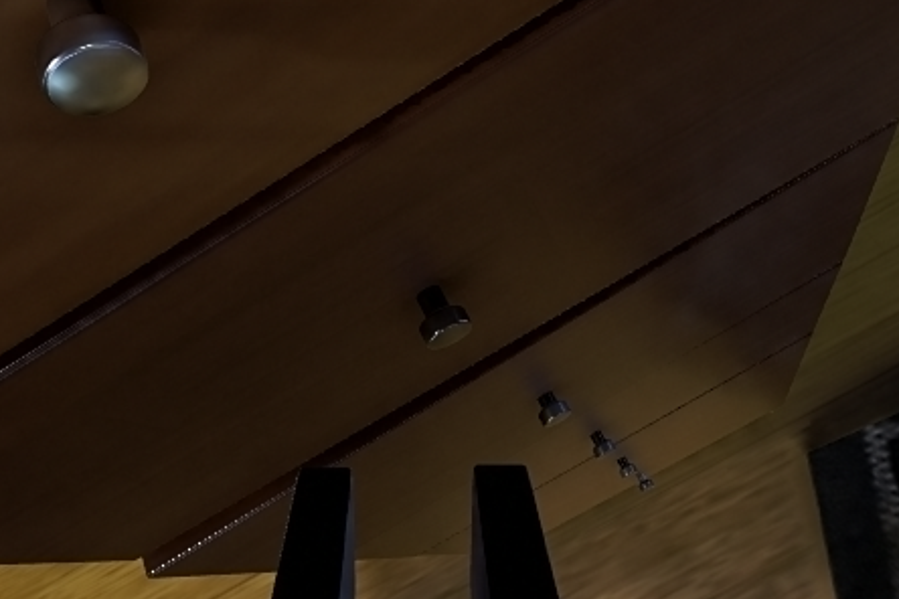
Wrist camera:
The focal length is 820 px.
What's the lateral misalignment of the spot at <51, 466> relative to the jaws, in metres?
Left by 0.100 metres
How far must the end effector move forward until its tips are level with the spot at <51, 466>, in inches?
4.3 inches
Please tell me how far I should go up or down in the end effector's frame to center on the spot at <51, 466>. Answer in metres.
Down by 0.057 metres
